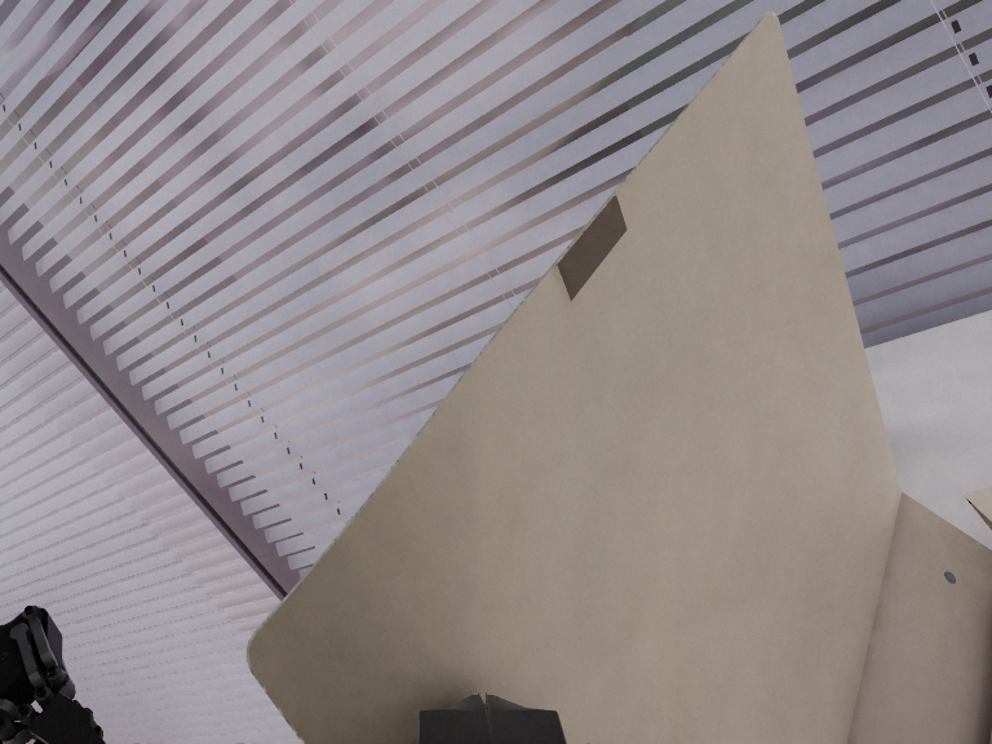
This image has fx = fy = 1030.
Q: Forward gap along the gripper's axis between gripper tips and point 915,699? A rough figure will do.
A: 8 in
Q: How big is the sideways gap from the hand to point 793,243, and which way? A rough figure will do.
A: 5 in to the right
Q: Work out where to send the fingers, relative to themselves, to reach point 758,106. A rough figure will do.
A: 4 in to the right, then 7 in up, then 5 in forward
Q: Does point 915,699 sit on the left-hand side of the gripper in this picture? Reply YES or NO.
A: NO
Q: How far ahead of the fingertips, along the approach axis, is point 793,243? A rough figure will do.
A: 6 in
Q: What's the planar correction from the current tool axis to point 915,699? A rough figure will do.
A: 7 in to the right, then 2 in down
